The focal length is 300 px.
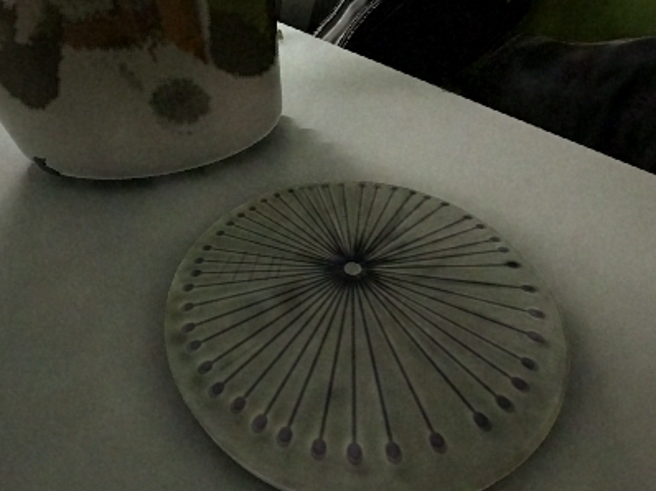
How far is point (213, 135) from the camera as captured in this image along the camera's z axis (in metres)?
0.141

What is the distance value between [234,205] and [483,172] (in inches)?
4.63

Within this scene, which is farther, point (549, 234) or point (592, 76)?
point (592, 76)

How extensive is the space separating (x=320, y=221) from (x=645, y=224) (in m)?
0.119

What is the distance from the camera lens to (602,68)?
0.489 meters

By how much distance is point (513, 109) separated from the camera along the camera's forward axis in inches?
22.84

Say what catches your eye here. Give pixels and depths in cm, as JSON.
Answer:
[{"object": "round patterned disc", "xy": [394, 366], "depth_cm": 6.6}]

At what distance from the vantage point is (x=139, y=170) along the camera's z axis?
13.4cm

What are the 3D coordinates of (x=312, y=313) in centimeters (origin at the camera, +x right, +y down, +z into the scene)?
(-0.5, 1.7, 7.6)

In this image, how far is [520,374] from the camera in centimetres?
6.6

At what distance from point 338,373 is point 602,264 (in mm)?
96

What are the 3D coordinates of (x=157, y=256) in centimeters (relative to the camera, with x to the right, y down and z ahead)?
(-6.2, 0.4, 10.3)

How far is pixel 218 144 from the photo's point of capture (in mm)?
145

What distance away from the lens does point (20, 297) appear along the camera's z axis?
0.088m

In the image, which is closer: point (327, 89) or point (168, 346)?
point (168, 346)

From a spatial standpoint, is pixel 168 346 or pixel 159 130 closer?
pixel 168 346

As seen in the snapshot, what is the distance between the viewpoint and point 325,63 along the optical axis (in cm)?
34.5

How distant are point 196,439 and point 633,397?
3.75 inches
